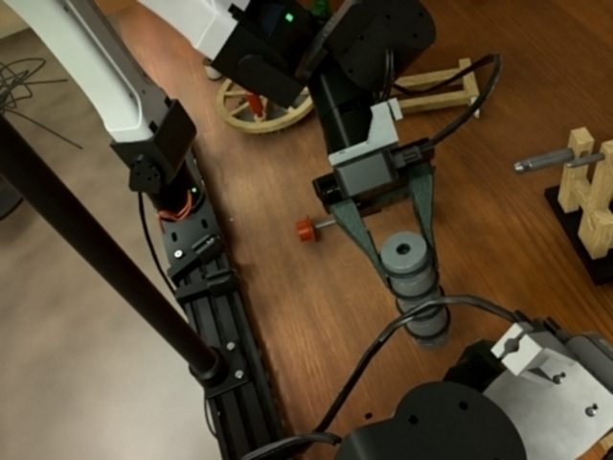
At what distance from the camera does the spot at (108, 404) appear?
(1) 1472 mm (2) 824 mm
(1) 1472 mm
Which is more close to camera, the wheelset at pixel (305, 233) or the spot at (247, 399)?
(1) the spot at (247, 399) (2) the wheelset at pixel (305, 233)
(1) the spot at (247, 399)
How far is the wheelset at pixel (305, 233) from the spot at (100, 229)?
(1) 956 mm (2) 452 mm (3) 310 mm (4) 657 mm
(3) 310 mm
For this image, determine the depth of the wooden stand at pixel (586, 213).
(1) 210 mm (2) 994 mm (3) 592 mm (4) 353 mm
(3) 592 mm
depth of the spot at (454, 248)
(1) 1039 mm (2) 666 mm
(2) 666 mm
